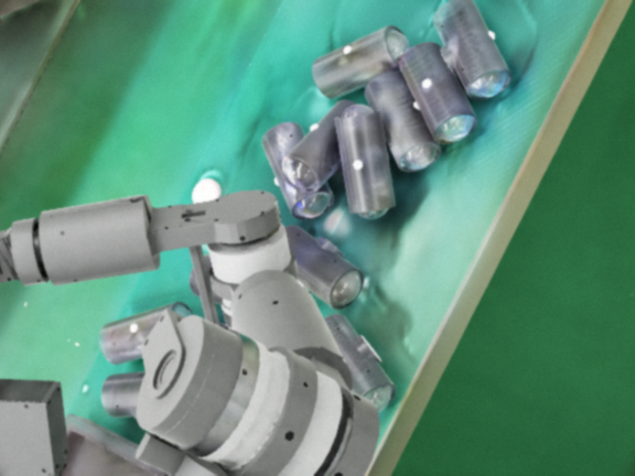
How far away does the spot at pixel x=553, y=456 sit from the point where this was shot (metres)? Return JSON. Answer: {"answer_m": 2.13}
How far away does the spot at pixel x=232, y=53 sit from the point where this was shot (metres)? Return JSON. Answer: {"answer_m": 1.73}
How far away does the cylinder at x=388, y=46 sit from the point where this was shot (metres)? Return JSON. Answer: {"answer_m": 1.54}
How far away does the spot at pixel x=573, y=106 sit from the point where this was shot (metres)? Return JSON. Answer: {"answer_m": 1.50}
How far away does the spot at pixel x=345, y=415 sit from the point where this was shot (metres)? Return JSON. Answer: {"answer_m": 1.01}
How far away does the spot at pixel x=193, y=201 sit from the point where this was shot (metres)? Return JSON. Answer: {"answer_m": 1.68}
